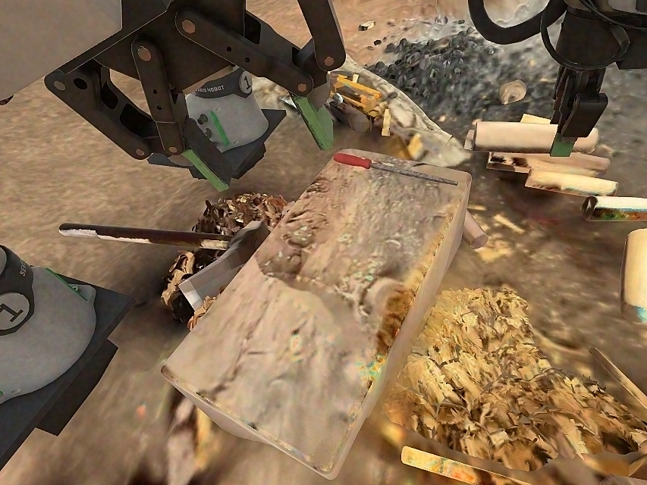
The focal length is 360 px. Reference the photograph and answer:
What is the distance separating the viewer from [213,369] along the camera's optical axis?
14.77 inches

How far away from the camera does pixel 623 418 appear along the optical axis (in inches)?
16.09

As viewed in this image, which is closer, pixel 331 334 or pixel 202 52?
pixel 202 52

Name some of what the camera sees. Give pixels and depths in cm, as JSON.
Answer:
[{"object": "big wooden chopping block", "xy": [314, 355], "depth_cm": 37.1}, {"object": "axe", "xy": [222, 270], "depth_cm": 57.0}]

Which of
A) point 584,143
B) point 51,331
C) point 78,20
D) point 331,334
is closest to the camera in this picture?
point 78,20

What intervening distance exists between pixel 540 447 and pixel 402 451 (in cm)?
14.8

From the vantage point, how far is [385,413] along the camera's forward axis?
0.397m

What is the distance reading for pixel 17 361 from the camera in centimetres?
41.1

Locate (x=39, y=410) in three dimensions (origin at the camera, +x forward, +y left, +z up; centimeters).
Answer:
(41.8, 34.0, -20.2)

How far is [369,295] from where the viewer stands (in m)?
0.411

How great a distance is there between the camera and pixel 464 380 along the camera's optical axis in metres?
0.458

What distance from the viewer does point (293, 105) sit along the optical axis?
101.9 centimetres

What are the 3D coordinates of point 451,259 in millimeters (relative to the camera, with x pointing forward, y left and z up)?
(612, -218, -29)

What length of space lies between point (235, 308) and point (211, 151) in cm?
24.0

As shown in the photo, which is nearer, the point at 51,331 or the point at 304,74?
the point at 304,74

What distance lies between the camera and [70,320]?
45.7 centimetres

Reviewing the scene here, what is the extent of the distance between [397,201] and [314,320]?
21.7 centimetres

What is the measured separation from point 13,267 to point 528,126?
2.200 feet
